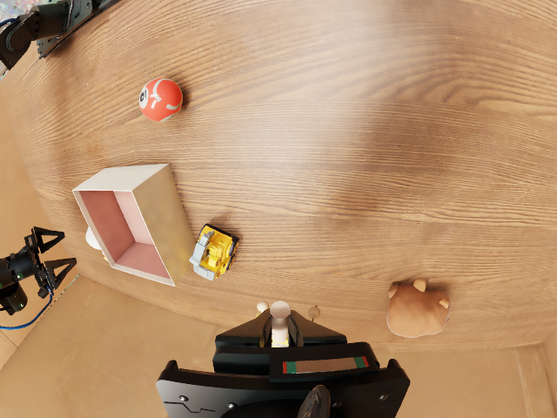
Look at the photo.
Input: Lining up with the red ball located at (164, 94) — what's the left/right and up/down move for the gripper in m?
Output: 0.141 to the left, 0.201 up
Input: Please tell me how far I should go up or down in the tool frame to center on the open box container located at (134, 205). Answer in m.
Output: 0.038 up
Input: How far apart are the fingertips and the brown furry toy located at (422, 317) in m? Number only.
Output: 0.263
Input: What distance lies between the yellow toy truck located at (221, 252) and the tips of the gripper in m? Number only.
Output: 0.221
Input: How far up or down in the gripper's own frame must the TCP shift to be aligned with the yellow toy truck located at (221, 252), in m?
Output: 0.021 down
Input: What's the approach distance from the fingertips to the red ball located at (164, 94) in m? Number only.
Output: 0.129
